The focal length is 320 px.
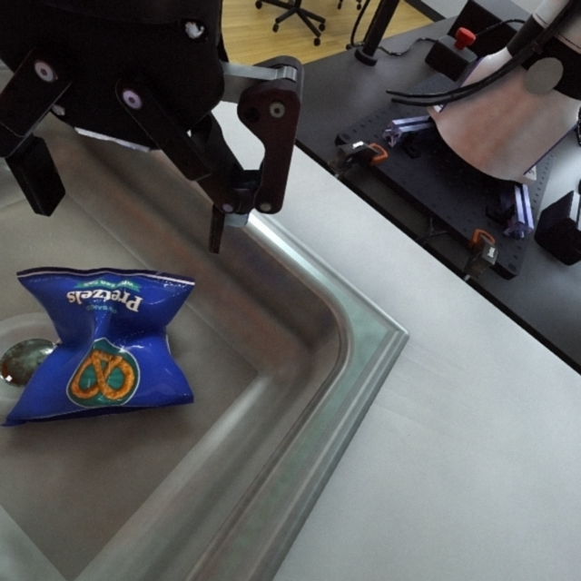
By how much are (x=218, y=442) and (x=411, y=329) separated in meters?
0.20

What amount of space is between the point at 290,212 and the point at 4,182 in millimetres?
319

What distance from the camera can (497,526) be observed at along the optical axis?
22.2 centimetres

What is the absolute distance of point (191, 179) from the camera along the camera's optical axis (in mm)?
138

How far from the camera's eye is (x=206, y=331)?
1.122 ft

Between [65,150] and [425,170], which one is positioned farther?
[425,170]

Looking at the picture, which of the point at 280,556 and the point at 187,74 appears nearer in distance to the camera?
the point at 187,74

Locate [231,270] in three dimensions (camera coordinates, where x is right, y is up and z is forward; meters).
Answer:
(-0.064, 0.021, 0.340)

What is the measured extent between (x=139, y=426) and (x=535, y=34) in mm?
569

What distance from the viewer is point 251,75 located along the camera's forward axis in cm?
11.4

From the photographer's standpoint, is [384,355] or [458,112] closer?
[384,355]

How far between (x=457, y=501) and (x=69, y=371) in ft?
0.99

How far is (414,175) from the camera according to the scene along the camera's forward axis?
44.4 centimetres

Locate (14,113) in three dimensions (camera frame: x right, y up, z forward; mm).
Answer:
(-101, 65, 116)

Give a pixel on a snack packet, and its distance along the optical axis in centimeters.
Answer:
(116, 305), 26.2 centimeters

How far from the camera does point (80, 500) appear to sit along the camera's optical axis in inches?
9.57

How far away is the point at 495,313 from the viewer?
0.34 metres

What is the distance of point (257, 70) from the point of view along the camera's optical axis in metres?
0.12
